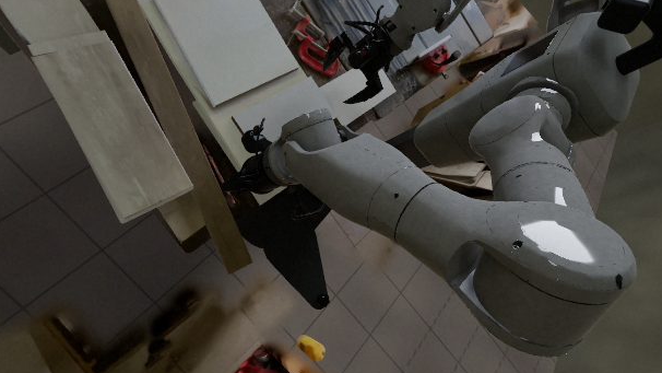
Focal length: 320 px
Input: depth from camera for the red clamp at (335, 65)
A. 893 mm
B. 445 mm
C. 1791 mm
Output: A
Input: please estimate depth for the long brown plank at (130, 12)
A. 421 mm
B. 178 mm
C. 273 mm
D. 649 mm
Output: D
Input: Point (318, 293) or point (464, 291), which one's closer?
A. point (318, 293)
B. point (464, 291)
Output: B
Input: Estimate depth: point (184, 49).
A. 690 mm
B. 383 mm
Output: A
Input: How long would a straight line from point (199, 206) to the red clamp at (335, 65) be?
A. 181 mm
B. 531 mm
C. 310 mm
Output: B
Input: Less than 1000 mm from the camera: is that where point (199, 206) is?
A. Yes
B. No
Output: A
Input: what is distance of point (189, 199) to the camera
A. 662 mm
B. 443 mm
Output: A
